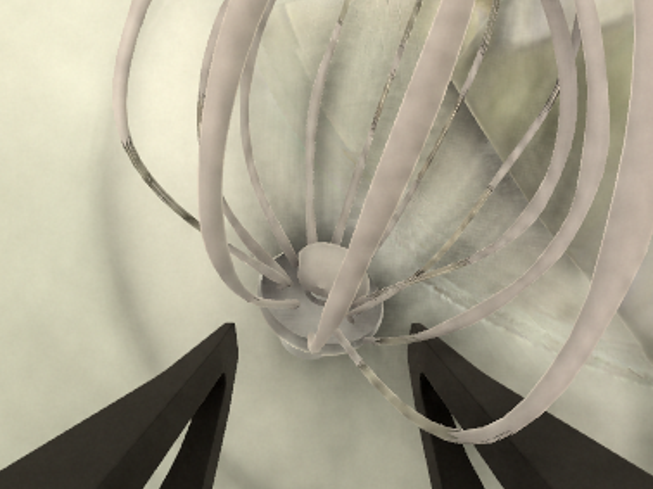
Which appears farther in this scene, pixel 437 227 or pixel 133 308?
pixel 133 308

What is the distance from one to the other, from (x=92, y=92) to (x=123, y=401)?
0.467 feet

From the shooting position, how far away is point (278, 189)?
147mm

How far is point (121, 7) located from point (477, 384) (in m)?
0.185

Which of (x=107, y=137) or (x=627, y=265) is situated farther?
(x=107, y=137)

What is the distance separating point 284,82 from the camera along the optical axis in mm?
143

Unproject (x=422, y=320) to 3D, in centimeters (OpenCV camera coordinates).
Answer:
(3.5, 2.7, 13.4)

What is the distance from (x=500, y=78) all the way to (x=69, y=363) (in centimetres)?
18.2

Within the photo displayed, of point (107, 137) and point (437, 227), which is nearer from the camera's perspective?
point (437, 227)

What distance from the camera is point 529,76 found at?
104 mm

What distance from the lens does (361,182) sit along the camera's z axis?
0.137 m

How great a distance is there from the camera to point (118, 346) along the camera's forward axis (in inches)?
6.29

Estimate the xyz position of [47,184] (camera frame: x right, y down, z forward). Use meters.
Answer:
(-0.114, -0.026, 0.145)

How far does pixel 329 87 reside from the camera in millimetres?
138

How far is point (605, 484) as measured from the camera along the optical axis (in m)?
0.051

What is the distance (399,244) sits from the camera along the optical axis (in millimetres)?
134

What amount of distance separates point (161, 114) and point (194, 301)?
3.40 inches
